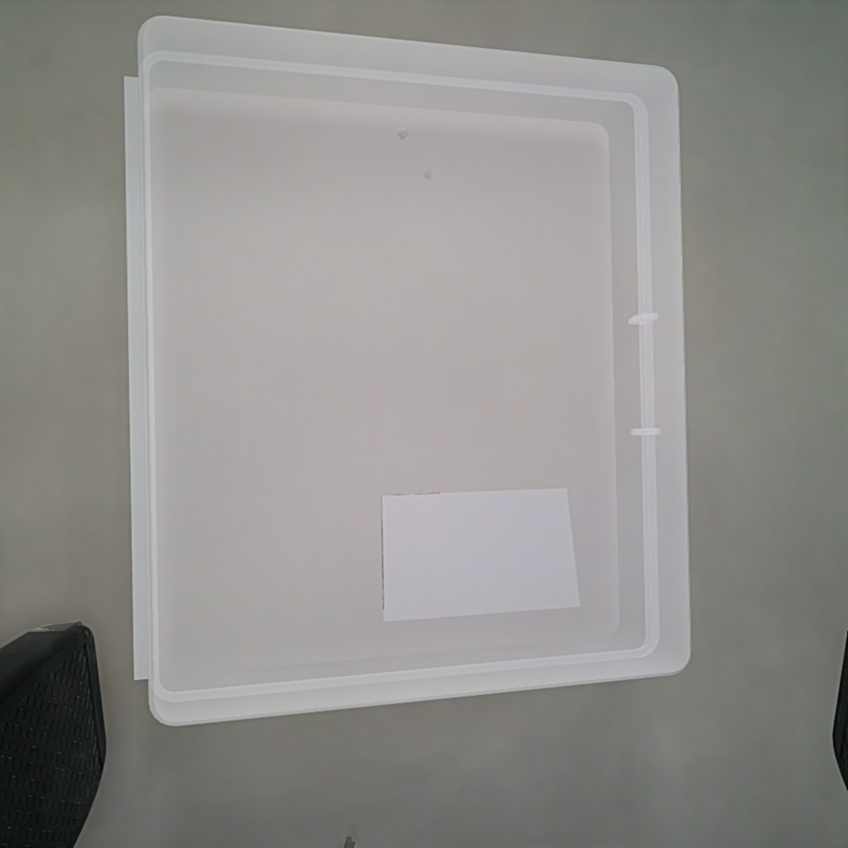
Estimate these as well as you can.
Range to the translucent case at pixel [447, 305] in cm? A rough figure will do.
15
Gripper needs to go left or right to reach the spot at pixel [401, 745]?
left
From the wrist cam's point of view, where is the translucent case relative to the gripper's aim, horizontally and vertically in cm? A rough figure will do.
left: 0 and up: 4
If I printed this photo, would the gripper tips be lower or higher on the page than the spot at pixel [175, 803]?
higher
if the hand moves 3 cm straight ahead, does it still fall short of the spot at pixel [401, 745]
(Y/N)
Y
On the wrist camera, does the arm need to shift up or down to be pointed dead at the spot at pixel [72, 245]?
up
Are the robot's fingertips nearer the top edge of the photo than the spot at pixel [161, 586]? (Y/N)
N
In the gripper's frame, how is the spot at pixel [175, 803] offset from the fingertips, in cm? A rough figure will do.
left: 5, down: 5 and forward: 3
